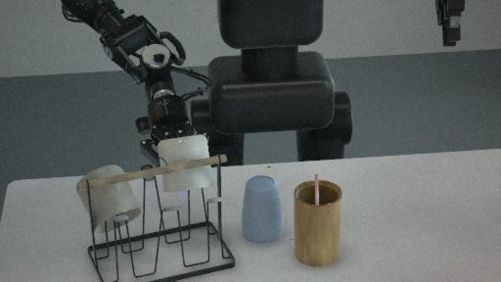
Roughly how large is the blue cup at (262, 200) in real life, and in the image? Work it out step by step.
Physical size ≈ 12.3 cm
Edges: (262, 175), (262, 243)
Apparent size = 243 − 175 = 68 px
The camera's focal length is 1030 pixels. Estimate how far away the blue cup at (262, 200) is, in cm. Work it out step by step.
Depth = focal length × physical size ÷ apparent size = 1030 × 12.3 ÷ 68 = 186.3 cm
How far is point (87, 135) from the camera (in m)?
3.670
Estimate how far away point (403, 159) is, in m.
2.111
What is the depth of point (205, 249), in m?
1.852
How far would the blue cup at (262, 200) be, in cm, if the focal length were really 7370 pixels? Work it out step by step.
Depth = focal length × physical size ÷ apparent size = 7370 × 12.3 ÷ 68 = 1333.1 cm
